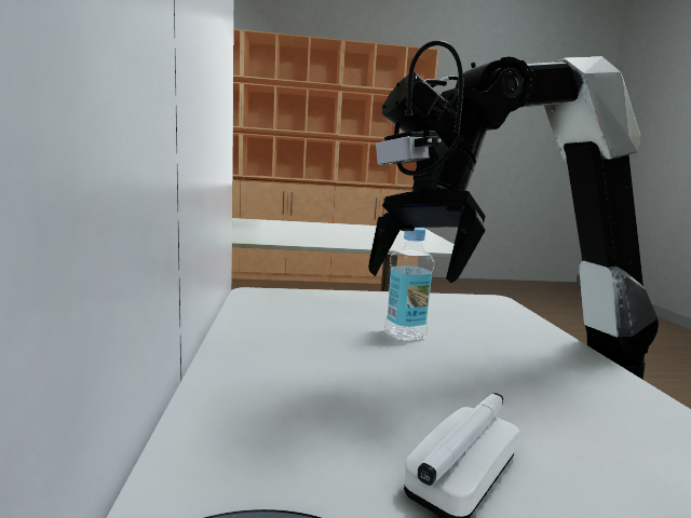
<question>How far does the camera sit from the clear water bottle near column 409, row 317, in millimetres?</question>
<answer>651 millimetres</answer>
<question>depth of the spot at column 436, row 147
Measure in millimetres.</question>
<answer>459 millimetres</answer>
<question>What's the z-distance of the white marker pen near column 477, row 423 from the camera, in millimetres?</question>
<answer>368 millimetres</answer>
<question>From this vantage point, how far off is the spot at column 642, row 291, in millimetres?</question>
<answer>628 millimetres</answer>
<question>Compute the depth of the spot at column 103, row 136 in camera coordinates. Measure in millimetres.</question>
<answer>282 millimetres</answer>
<question>Which is closer to the camera if you compare the spot at column 430, row 44 and the spot at column 509, row 503?</question>
<answer>The spot at column 509, row 503</answer>
<question>If I'm looking through this camera, how far away is the spot at column 112, row 260, in millimetres?</question>
<answer>305 millimetres</answer>
